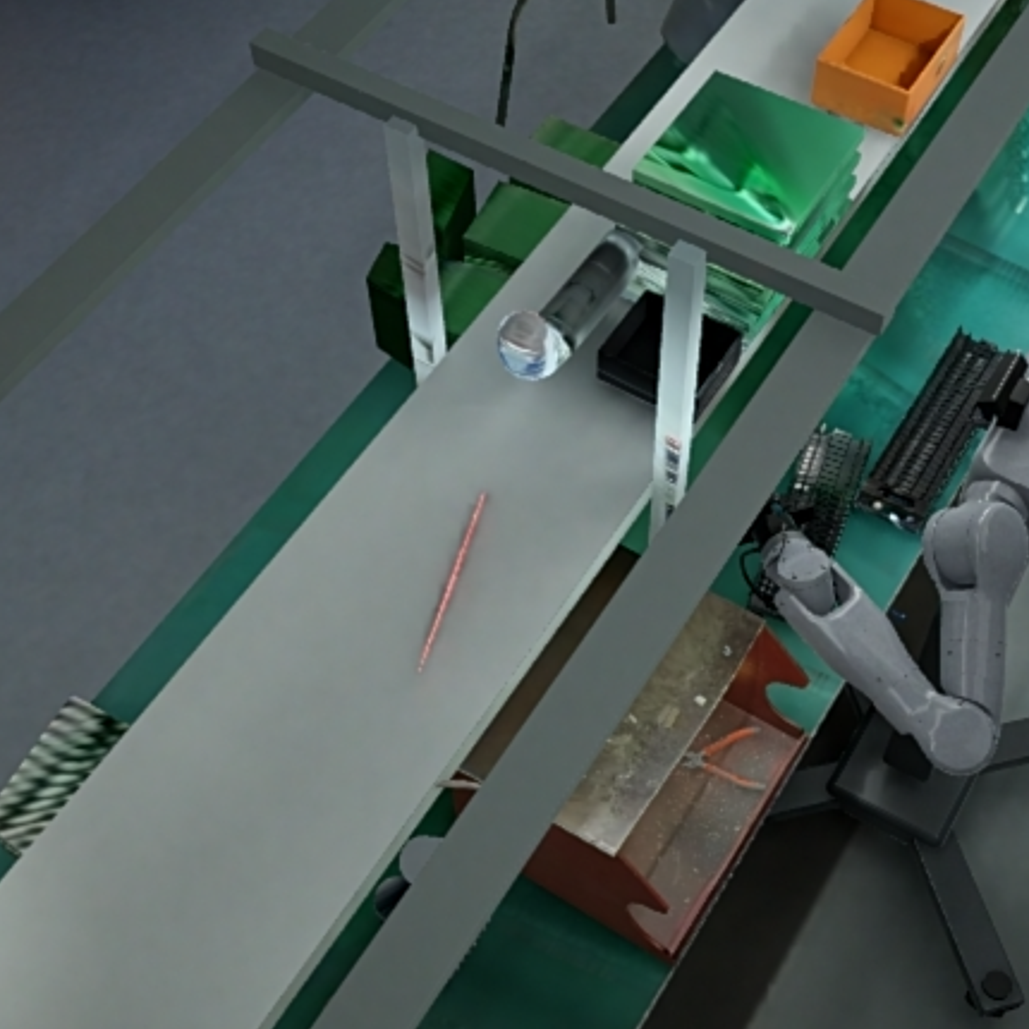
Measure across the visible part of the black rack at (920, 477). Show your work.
Physical size: about 12.6 cm
Opposite edges: (908, 409), (966, 443)
Size in the image = sqrt((966 - 908)^2 + (443 - 409)^2) = 67 px
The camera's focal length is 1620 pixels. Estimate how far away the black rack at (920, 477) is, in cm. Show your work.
Depth = focal length * physical size / size in the image = 1620 * 12.6 / 67 = 304.7 cm
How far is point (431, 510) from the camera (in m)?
2.454
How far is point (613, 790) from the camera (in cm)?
238.1
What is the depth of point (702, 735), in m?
2.751
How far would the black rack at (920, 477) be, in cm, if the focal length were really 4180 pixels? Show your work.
Depth = focal length * physical size / size in the image = 4180 * 12.6 / 67 = 786.1 cm
